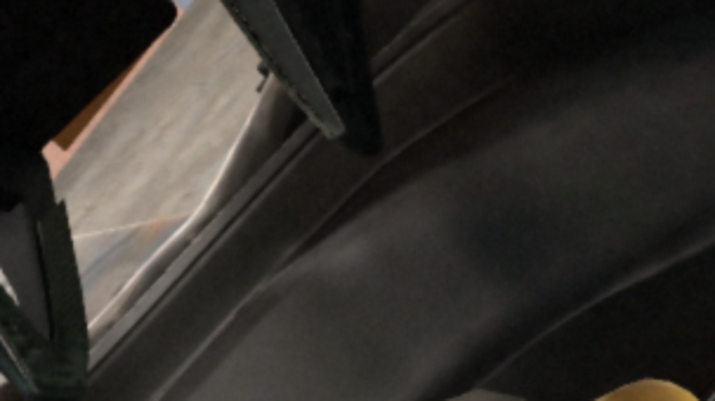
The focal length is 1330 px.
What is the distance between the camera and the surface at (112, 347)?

Roughly 308 millimetres

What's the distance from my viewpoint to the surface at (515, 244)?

Roughly 307 millimetres

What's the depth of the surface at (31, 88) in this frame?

Roughly 303 millimetres

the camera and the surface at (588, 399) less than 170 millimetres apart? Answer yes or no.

No

